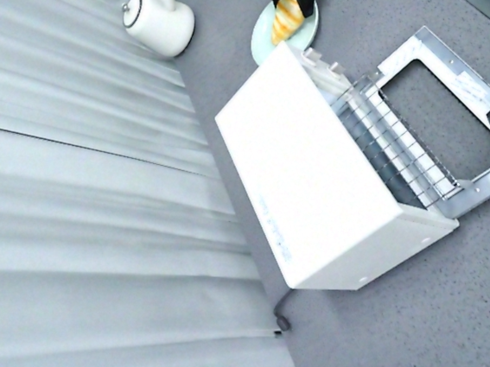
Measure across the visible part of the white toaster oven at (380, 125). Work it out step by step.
True size: about 39.5 cm
Endpoints: (256, 213), (468, 65)
Apparent size = sqrt((468 - 256)^2 + (213 - 65)^2) = 259 px
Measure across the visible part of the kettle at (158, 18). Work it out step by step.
True size: about 15.8 cm
Endpoints: (141, 41), (174, 0)
Apparent size = sqrt((174 - 141)^2 + (41 - 0)^2) = 53 px
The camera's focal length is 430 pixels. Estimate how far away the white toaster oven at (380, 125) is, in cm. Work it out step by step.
Distance from the camera = focal length * true size / apparent size = 430 * 39.5 / 259 = 65.6 cm
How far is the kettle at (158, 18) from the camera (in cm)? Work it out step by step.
Distance from the camera = focal length * true size / apparent size = 430 * 15.8 / 53 = 128.2 cm
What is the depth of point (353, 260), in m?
0.597
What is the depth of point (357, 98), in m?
0.775
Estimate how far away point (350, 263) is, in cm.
60.5
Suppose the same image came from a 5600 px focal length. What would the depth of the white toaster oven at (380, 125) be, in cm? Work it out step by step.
Distance from the camera = focal length * true size / apparent size = 5600 * 39.5 / 259 = 854.1 cm
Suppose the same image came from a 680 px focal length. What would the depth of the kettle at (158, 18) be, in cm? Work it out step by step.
Distance from the camera = focal length * true size / apparent size = 680 * 15.8 / 53 = 202.7 cm
